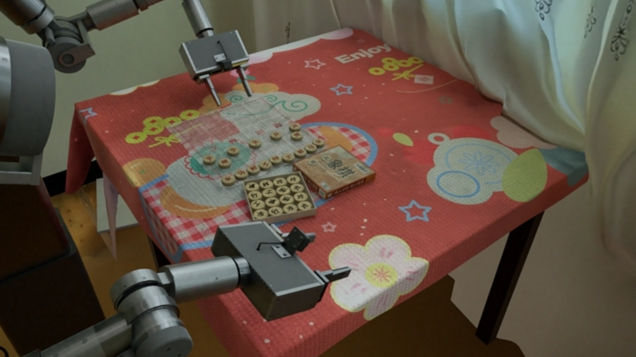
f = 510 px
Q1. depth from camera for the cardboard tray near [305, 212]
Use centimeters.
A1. It's 96.6 cm away.

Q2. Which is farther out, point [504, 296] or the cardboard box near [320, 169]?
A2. Point [504, 296].

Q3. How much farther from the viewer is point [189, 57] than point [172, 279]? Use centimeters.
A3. That's about 64.1 cm.

